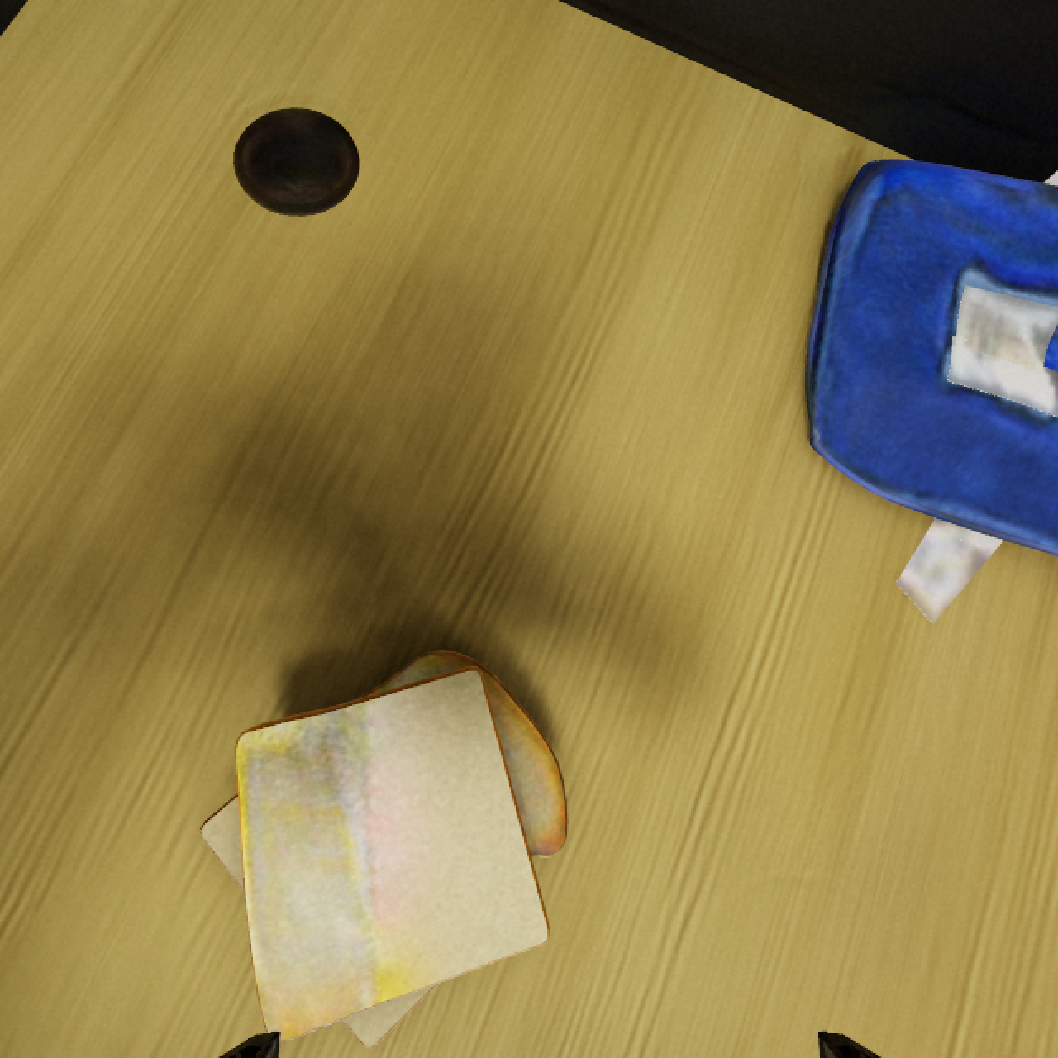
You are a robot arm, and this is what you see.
- Looking at the picture, what's the actual width of the bread slice at (334, 901)? Measure in inches. Roughly is fine.
- ~4 inches
- Checking: how far is the bread slice at (334, 901) from my camera right now? Measure in inches. Roughly is fine.
- ~8 inches
